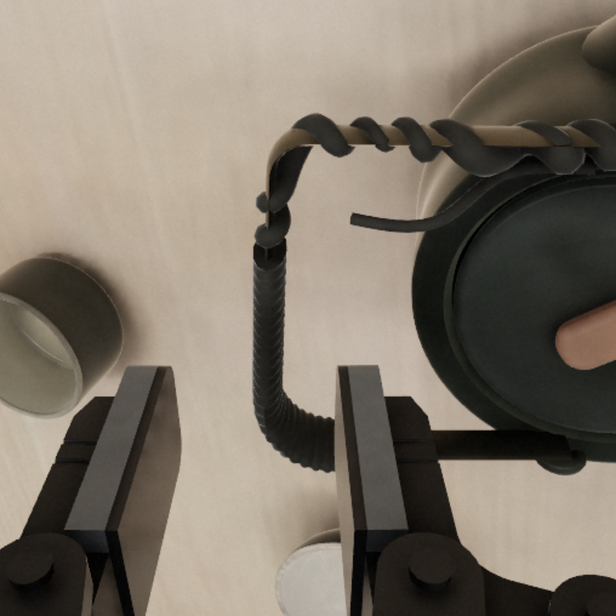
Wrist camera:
camera-to-dark grey-green cup at column 24, row 312 distance:
302 mm
the point at column 4, row 279 distance from the dark grey-green cup at column 24, row 312:
38 mm
measured depth of the black teapot at column 588, row 120:
131 mm
the point at column 321, row 483 z-depth:
300 mm
distance from camera to the point at column 104, row 12:
228 mm
